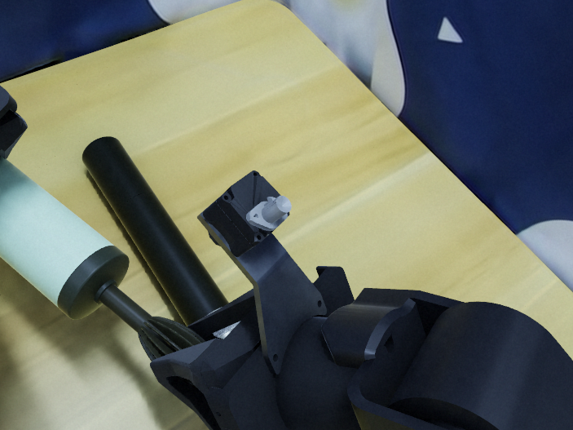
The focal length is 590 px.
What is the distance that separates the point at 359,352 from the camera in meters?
0.239

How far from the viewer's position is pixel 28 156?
50.7 cm

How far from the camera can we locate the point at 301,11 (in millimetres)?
717

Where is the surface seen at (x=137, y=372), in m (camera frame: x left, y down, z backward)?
(0.108, 0.114, -0.428)

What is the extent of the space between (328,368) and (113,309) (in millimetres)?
157

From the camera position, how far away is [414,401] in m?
0.214

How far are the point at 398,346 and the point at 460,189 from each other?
0.362m

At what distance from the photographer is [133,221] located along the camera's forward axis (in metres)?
0.456

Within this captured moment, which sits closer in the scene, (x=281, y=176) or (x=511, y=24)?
(x=511, y=24)

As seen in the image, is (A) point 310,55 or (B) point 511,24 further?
(A) point 310,55

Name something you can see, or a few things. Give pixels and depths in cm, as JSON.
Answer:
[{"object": "black microphone", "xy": [168, 246], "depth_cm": 44.3}]

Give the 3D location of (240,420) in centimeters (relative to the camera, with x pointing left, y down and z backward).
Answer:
(1.9, 8.6, -24.7)

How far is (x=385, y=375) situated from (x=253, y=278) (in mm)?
68

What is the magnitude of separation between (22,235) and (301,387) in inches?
7.64

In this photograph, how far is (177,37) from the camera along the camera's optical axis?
621 millimetres

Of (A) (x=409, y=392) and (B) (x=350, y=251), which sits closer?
(A) (x=409, y=392)

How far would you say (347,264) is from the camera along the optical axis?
51.3 centimetres

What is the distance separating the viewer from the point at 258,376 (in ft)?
0.845
